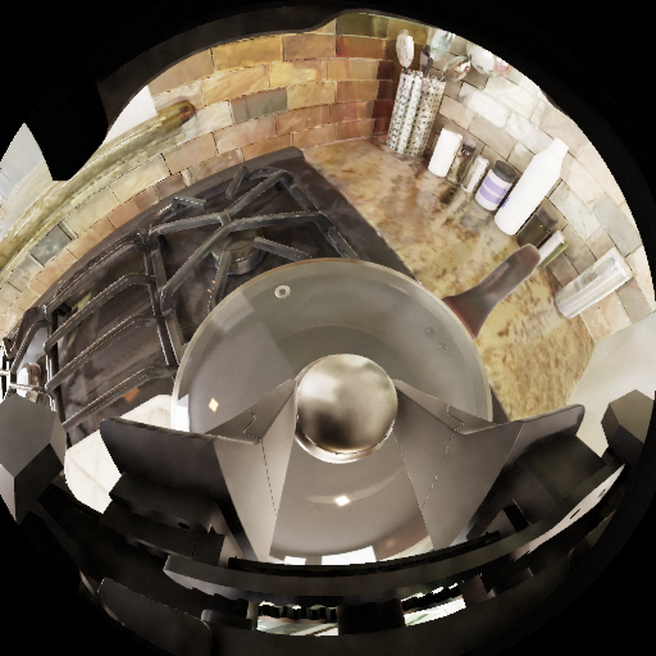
1. Report the depth difference of the stovetop @ 169,355 with respect to pixel 177,547. Answer in cm.
18.8 cm
2. How far from the camera would you say the tall silver can @ 574,292 is, in cm?
26.4 cm
3. Between the spice jar @ 492,196 and the tall white container @ 534,188, which is nearer the lens?
the tall white container
4. Need depth of the small white shaker @ 445,160 from the camera. Answer in cm.
36.4 cm
